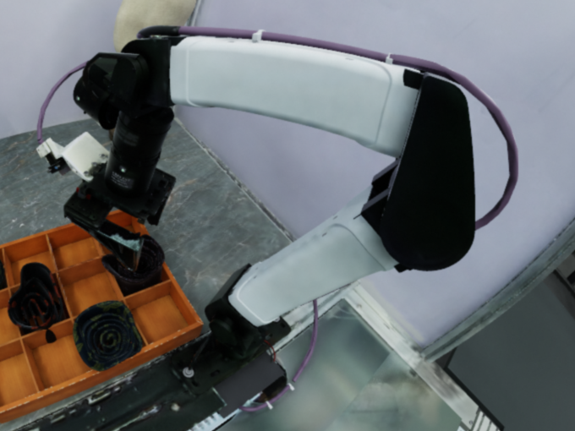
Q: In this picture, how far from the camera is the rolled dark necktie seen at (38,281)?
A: 33.5 centimeters
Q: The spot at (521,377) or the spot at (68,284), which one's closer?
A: the spot at (68,284)
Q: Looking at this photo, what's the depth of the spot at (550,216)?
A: 37.5 centimeters
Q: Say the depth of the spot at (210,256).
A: 57.5 centimeters
